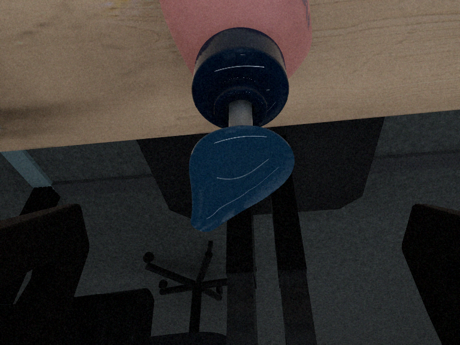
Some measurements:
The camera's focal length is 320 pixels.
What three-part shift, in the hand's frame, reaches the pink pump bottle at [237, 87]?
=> left 0.002 m; up 0.027 m; forward 0.043 m
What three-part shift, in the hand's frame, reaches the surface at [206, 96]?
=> left 0.013 m; up 0.022 m; forward 0.051 m
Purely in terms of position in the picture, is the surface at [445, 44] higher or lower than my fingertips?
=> higher
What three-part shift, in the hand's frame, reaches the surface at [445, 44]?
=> right 0.156 m; up 0.032 m; forward 0.189 m
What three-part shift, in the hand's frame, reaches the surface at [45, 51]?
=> left 0.146 m; up 0.026 m; forward 0.195 m
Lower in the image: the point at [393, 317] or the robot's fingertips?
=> the point at [393, 317]
